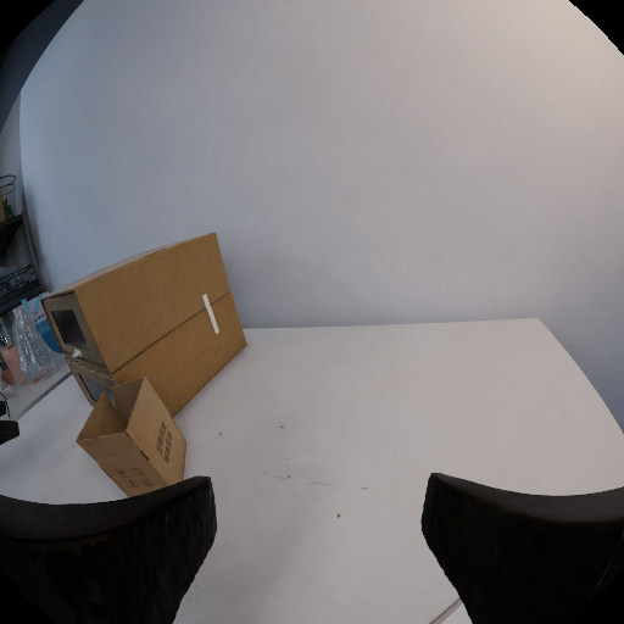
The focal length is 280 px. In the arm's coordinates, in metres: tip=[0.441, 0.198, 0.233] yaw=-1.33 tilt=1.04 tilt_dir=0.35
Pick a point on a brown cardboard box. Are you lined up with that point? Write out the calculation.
Brown cardboard box: pixel (106, 334)
Where the gripper would land if lowered straight down: (357, 597)
Gap right in the picture ≈ -0.316 m
Gap up in the picture ≈ 0.253 m
Picture right, in the arm's axes = (cos(yaw), sin(yaw)) = (cos(-1.33), sin(-1.33)) = (0.238, -0.971)
Picture up, in the arm's axes = (-sin(yaw), cos(yaw)) = (0.971, 0.238)
Move = gap right * picture right + gap up * picture up = -0.316 * (0.238, -0.971) + 0.253 * (0.971, 0.238) = (0.170, 0.367) m
Goal = tip + move = (0.441, 0.198) + (0.170, 0.367) = (0.611, 0.565) m
Distance to move = sqrt(0.170^2 + 0.367^2) = 0.404 m
Lined up (within 0.02 m)? 0.404 >= 0.02, so no
